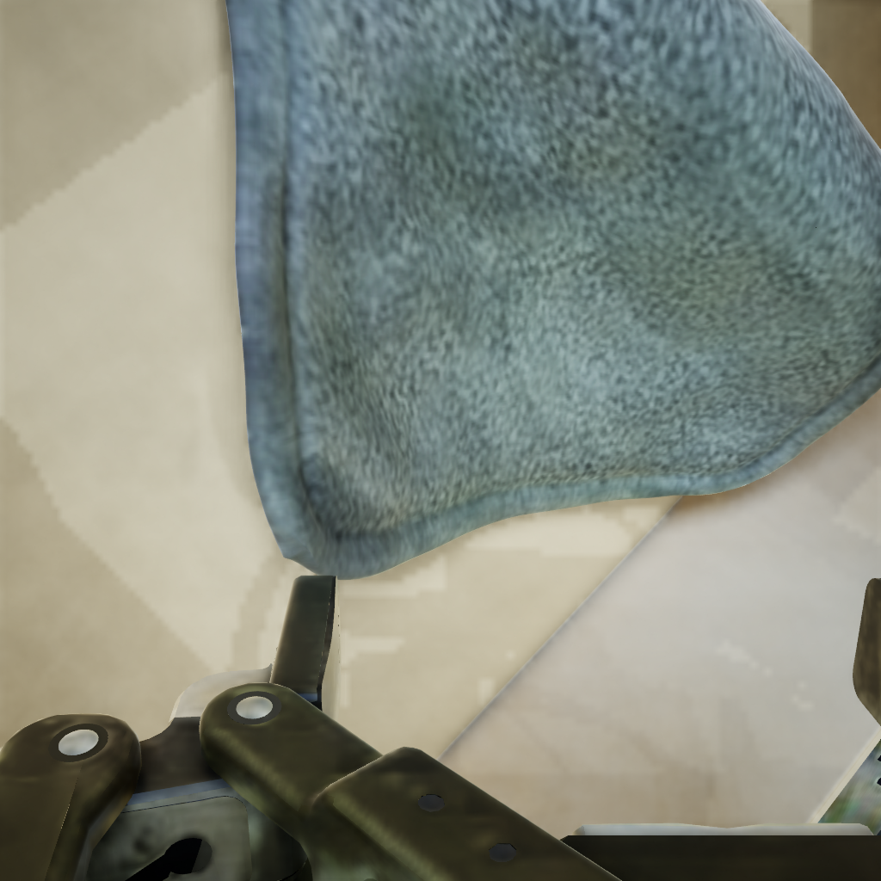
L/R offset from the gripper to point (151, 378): left 8.1 cm
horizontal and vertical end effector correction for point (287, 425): left 5.5 cm / up 2.6 cm
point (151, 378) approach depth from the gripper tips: 2.5 cm
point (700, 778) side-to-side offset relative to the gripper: right 5.4 cm
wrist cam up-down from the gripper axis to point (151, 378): up 3.4 cm
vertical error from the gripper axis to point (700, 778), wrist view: down 10.4 cm
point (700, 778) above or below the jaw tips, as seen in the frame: below
